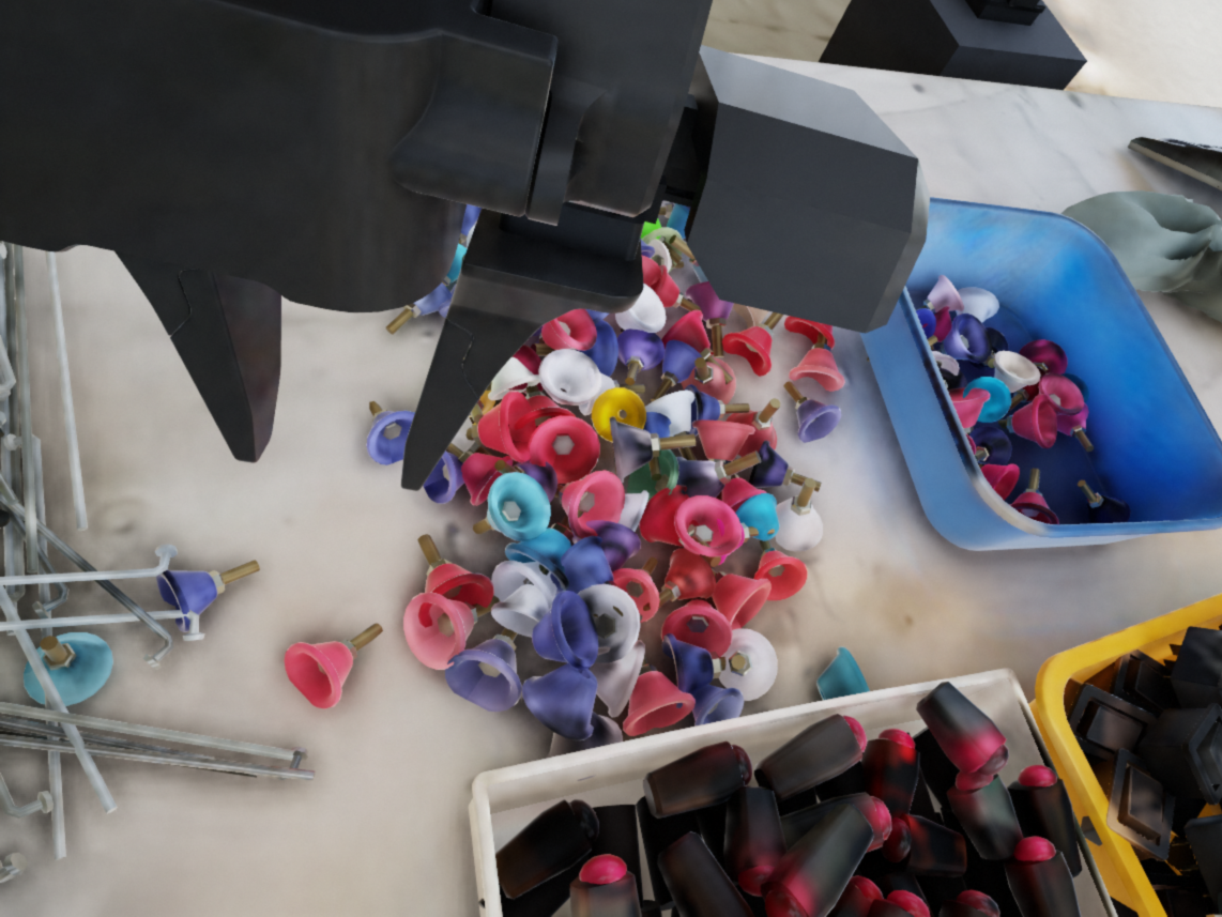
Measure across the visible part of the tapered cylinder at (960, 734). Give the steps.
Physical size ≈ 1.9 cm
Endpoints: (942, 750), (985, 713)
Apparent size = √((985 − 942)² + (750 − 713)²) = 57 px
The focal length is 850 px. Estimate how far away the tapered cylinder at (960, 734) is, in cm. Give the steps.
Distance from the camera = focal length × physical size / apparent size = 850 × 1.9 / 57 = 28.3 cm
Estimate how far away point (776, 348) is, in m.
0.41
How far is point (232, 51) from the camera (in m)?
0.06
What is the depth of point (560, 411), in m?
0.32
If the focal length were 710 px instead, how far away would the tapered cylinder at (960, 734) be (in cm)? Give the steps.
Distance from the camera = focal length × physical size / apparent size = 710 × 1.9 / 57 = 23.7 cm
